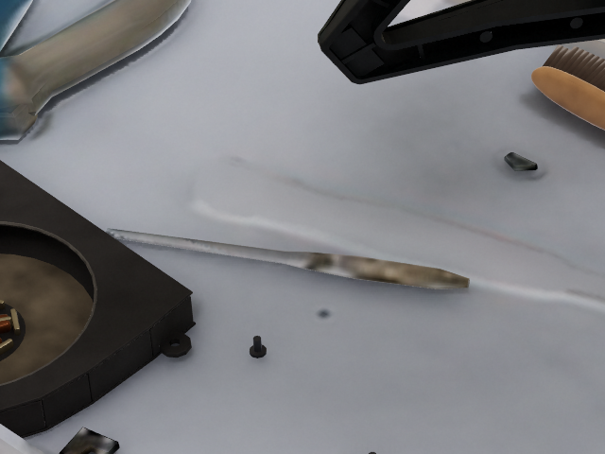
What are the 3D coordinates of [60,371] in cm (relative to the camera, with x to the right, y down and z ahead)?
(-5.6, 3.3, 49.5)

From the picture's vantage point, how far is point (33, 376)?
49.4cm

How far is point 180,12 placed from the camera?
2.016 feet

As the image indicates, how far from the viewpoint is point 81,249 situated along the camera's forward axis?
0.53m

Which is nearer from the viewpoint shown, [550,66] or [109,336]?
[109,336]

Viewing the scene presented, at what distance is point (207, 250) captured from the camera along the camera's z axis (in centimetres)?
54.0

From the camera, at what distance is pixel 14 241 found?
547mm

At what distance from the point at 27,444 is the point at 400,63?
111mm

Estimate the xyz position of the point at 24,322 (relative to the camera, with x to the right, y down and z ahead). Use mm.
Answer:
(-68, 23, 523)

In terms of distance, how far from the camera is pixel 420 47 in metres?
0.45

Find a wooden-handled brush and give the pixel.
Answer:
(594,94)

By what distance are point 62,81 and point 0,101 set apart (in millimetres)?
20

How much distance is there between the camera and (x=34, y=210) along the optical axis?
54.0 centimetres

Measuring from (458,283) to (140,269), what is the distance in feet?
0.25

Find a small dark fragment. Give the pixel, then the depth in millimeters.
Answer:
[520,163], 561 millimeters

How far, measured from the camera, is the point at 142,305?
0.51 meters

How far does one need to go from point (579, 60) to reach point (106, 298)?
152 millimetres

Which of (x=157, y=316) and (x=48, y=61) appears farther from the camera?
(x=48, y=61)

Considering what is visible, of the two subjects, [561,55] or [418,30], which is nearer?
[418,30]
